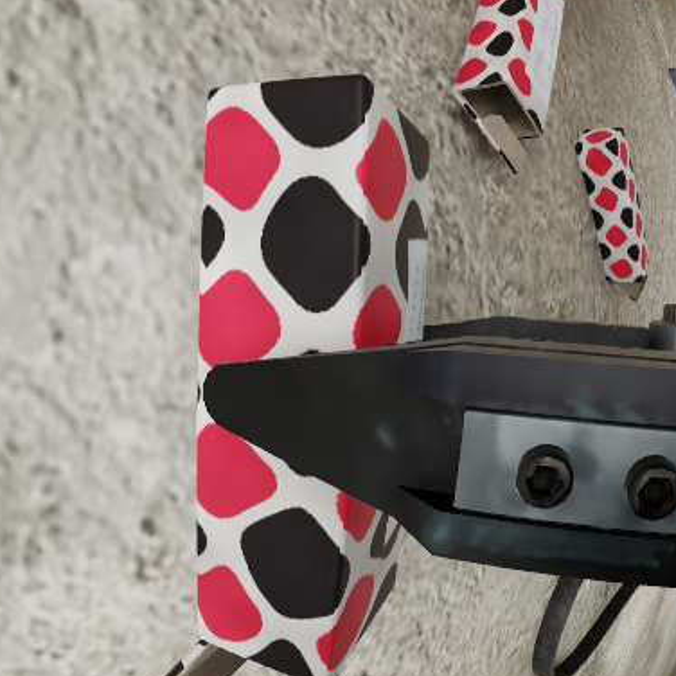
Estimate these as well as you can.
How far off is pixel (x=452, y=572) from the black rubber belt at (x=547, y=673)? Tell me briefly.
Going straight from the black rubber belt at (x=547, y=673) to pixel (x=452, y=572) covers 7.5 inches.
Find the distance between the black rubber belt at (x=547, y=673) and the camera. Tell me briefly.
Looking through the camera, the black rubber belt at (x=547, y=673) is about 12.4 inches away.
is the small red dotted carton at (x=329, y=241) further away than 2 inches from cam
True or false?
True
